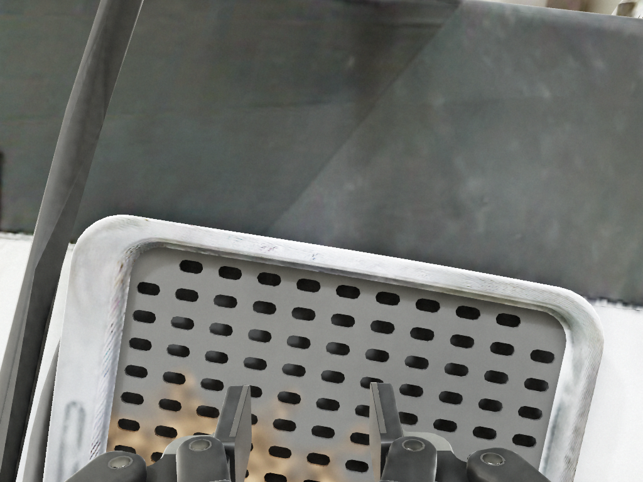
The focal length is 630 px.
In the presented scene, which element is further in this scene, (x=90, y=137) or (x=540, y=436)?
(x=540, y=436)

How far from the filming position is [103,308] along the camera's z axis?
27.9 centimetres

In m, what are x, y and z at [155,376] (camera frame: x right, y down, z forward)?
(-0.077, 0.063, 0.291)

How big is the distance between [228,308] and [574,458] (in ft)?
0.545

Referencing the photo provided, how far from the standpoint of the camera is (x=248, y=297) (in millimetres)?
284

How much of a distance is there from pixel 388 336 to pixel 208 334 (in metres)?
0.082

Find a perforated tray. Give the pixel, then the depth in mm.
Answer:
(90, 364), 283 mm

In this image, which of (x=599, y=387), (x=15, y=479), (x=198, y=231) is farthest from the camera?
(x=599, y=387)

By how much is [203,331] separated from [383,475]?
0.521ft

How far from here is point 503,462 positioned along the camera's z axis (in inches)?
5.87

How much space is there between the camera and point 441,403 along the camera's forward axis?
284mm

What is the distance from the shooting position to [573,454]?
27.4cm

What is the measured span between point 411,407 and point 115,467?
16.5 centimetres

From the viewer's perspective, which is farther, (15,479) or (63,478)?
(63,478)

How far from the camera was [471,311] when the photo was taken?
0.955 ft

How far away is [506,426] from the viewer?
284 millimetres

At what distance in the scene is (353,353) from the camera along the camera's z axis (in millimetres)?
284

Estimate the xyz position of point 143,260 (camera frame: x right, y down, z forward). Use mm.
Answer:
(-81, 9, 285)
